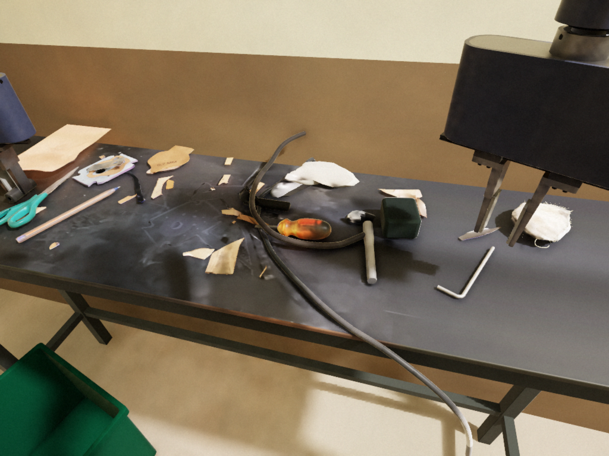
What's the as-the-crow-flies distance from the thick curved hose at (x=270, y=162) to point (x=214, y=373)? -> 38.0 inches
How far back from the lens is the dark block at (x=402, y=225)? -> 18.1 inches
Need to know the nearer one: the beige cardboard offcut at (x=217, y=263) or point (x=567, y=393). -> point (x=567, y=393)
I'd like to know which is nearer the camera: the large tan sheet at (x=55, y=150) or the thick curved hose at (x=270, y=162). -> the thick curved hose
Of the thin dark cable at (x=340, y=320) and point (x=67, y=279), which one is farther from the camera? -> point (x=67, y=279)
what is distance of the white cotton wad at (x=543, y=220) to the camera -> 17.6 inches
